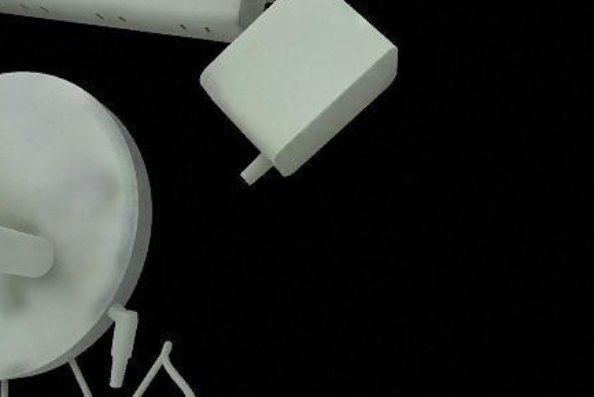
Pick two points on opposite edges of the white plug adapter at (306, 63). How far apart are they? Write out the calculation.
Physical size ≈ 6.5 cm
Endpoints: (240, 130), (357, 13)
Apparent size = √((357 - 240)² + (130 - 13)²) = 165 px
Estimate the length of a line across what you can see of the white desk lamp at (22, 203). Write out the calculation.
Physical size ≈ 14.7 cm
Endpoints: (14, 377), (29, 73)
Apparent size = √((29 - 14)² + (377 - 73)²) = 304 px
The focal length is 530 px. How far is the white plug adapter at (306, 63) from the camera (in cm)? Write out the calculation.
Depth = focal length × physical size / apparent size = 530 × 6.5 / 165 = 20.9 cm
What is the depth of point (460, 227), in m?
0.215
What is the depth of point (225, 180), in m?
0.244
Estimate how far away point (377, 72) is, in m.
0.210
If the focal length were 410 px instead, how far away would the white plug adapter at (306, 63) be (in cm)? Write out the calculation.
Depth = focal length × physical size / apparent size = 410 × 6.5 / 165 = 16.2 cm
